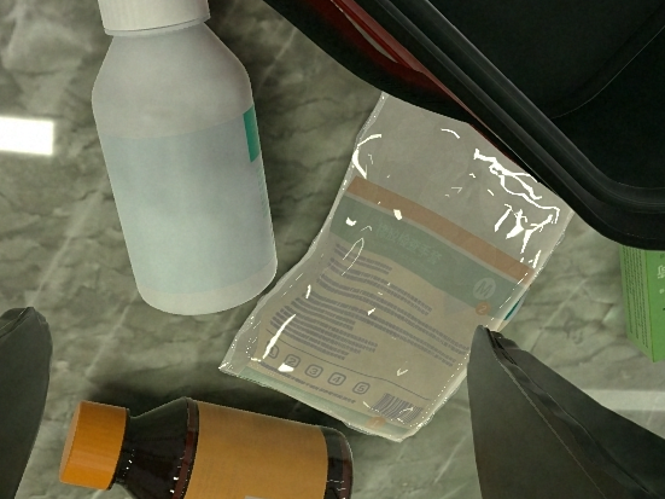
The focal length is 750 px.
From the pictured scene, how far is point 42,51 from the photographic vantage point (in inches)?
8.59

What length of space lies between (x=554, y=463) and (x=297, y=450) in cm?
17.7

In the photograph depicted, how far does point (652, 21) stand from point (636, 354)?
14.3 cm

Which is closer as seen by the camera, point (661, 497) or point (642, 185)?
point (661, 497)

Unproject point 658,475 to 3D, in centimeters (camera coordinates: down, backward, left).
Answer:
(2.5, -8.3, -3.6)

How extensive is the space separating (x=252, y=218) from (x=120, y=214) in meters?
0.04

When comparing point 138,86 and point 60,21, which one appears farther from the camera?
point 60,21

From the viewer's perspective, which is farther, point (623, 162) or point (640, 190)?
point (623, 162)

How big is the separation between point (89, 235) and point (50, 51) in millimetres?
60

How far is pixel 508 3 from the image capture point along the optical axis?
232mm

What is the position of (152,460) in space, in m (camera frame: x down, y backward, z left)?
(0.071, -0.248, 0.060)

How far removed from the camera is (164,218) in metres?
0.20

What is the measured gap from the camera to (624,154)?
0.22 meters

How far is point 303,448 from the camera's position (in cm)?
26.8

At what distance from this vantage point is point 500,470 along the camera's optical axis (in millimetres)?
122

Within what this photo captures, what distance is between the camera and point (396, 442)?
0.32m

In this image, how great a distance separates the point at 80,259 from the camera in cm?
24.9
